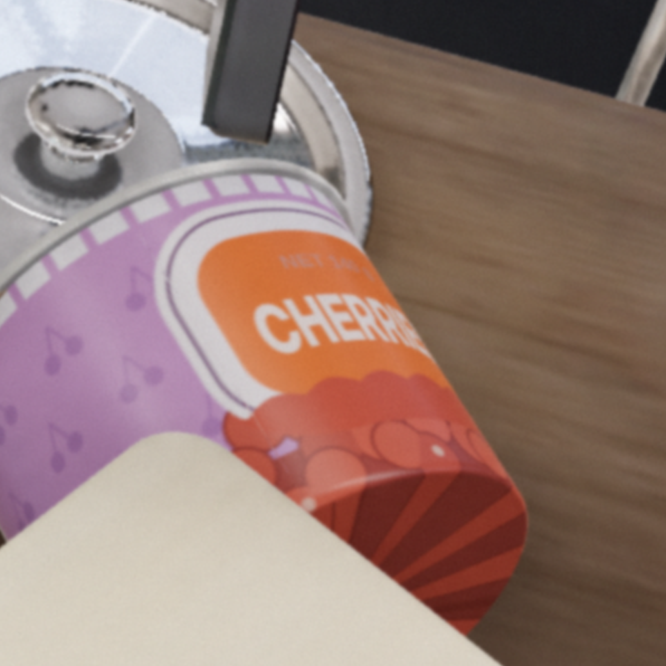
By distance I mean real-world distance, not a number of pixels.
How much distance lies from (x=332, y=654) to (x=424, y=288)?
7.92 inches

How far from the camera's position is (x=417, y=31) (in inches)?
51.27

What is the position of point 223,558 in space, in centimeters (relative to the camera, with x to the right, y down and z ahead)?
(-1.2, 2.4, 39.4)

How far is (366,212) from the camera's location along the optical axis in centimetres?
58.8

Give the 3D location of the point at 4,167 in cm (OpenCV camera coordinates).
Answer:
(-5.1, -2.6, 57.5)

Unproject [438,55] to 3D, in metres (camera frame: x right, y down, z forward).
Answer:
(0.018, -0.047, 0.623)

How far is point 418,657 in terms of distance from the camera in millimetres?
391

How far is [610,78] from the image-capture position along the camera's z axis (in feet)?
4.297

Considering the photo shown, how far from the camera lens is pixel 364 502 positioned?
472 mm

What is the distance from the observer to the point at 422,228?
0.594 metres

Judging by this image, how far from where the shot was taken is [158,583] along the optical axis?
389 millimetres

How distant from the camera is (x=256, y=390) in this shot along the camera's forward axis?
476 millimetres

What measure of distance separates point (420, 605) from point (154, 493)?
0.031 m

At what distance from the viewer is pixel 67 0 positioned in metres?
0.609

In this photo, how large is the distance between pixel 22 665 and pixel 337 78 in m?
0.249

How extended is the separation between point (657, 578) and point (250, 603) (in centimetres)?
17.5

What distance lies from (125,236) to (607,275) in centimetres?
12.9
